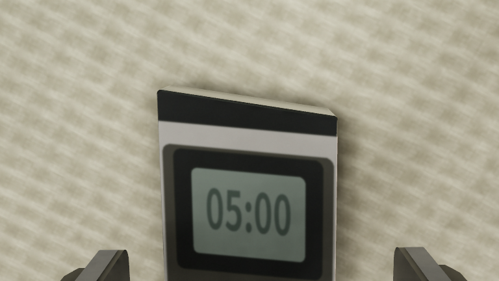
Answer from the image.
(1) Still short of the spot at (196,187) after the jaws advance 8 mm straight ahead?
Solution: Yes.
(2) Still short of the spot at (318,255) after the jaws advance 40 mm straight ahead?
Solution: No.
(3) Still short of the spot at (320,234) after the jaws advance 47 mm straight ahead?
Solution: No.
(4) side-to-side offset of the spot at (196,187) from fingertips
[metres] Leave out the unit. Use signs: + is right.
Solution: -0.020
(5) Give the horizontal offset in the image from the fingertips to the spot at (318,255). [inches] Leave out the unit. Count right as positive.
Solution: 0.7
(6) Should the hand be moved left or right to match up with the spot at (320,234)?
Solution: right
